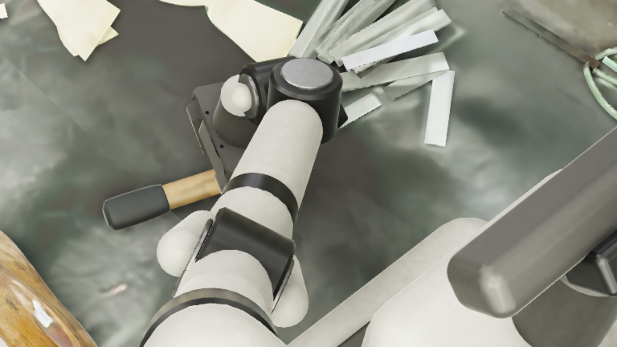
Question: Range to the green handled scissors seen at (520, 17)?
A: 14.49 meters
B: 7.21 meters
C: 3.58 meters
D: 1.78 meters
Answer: D

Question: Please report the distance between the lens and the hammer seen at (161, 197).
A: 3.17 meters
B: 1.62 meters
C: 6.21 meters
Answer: B

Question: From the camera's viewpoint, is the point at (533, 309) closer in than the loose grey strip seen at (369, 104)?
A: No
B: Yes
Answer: B

